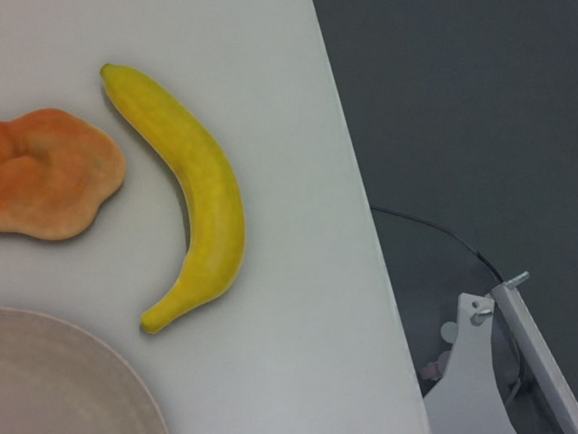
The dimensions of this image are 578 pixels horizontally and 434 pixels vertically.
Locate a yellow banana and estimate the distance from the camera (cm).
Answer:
(170,132), 37.0 cm

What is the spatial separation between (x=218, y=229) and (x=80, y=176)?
0.307 feet

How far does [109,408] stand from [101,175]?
5.58 inches

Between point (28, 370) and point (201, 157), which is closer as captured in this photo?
point (28, 370)

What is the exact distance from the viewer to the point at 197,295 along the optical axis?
1.114ft

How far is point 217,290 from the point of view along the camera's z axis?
1.130ft

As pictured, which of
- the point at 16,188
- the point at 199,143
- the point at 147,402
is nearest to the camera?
the point at 147,402

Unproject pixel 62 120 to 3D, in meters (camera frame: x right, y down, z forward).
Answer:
(-0.146, -0.062, 0.363)

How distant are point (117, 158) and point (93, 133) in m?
0.022

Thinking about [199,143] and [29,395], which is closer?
[29,395]

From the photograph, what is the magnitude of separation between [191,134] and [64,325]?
0.142 meters

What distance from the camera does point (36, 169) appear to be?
0.340 m

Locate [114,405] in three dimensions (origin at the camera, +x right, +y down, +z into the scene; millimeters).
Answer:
(-100, 108, 324)

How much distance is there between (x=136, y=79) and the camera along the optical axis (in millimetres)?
384

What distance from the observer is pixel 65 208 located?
0.344 metres

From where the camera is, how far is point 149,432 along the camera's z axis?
31.5 cm

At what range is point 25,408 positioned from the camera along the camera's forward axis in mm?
318

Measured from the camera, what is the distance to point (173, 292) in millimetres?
339
